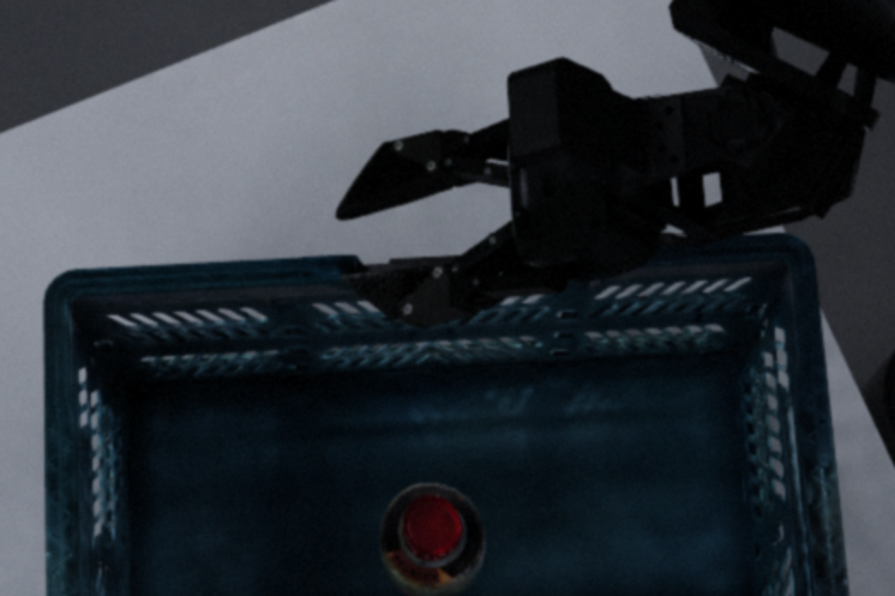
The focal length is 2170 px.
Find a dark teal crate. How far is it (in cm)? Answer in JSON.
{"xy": [211, 506], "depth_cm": 142.8}
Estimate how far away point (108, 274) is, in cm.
121.7
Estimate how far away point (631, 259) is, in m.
1.092
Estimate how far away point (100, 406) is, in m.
1.335
